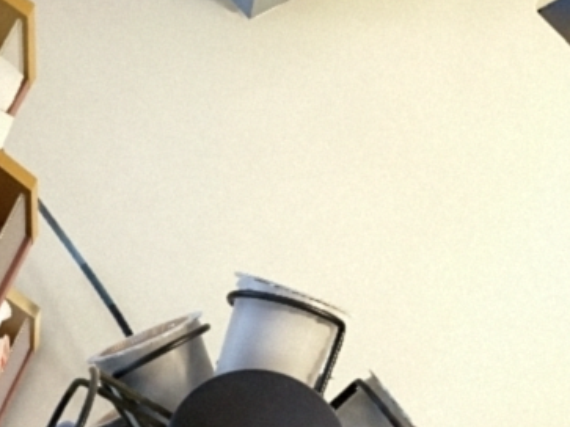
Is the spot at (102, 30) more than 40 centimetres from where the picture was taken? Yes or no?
Yes.

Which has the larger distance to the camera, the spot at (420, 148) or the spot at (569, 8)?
The spot at (569, 8).

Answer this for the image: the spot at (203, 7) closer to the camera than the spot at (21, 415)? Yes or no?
No.

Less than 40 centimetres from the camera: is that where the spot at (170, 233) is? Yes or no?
No.

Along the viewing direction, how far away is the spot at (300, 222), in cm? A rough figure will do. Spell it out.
Ninety-six centimetres.

